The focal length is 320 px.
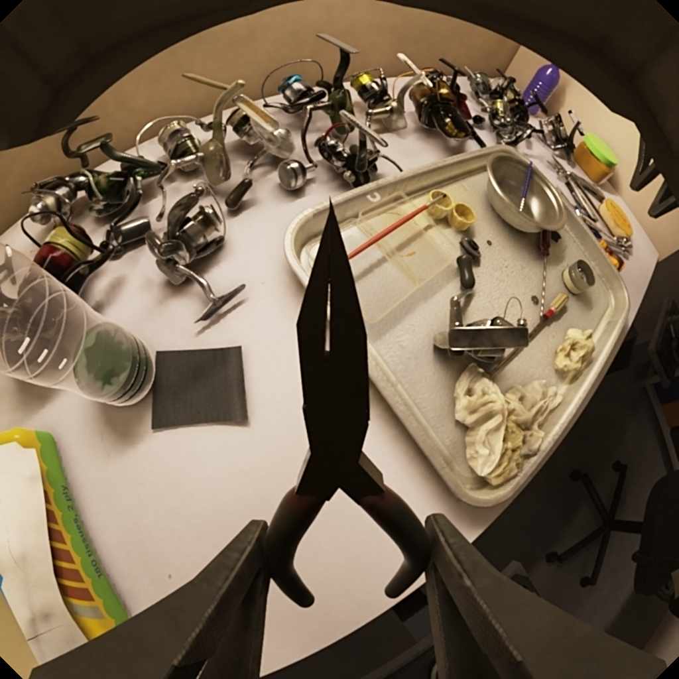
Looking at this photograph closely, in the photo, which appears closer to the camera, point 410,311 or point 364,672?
point 410,311

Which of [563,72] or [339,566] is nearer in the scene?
[339,566]

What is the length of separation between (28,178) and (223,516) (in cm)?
45.7

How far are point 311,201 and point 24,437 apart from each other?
35.7 centimetres

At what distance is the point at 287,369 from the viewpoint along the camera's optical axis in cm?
26.4

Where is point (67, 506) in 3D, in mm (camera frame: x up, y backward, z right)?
(-141, -175, -230)

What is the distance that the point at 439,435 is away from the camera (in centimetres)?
26.5

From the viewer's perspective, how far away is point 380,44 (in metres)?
0.368

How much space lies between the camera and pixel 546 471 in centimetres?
103.7

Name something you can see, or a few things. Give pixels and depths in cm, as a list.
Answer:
- black needle nose pliers (342, 466): 6.1 cm
- fishing reel (182, 140): 27.4 cm

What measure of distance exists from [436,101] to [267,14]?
25.6cm

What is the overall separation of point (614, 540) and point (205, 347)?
197.6 centimetres

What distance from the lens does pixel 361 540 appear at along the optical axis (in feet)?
0.752

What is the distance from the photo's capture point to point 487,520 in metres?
0.248

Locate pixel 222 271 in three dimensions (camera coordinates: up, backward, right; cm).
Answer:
(6.4, -28.2, -11.0)

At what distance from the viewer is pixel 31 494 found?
0.136 meters

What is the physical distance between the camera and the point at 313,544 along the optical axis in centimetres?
22.3

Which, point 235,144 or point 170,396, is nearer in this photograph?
point 170,396
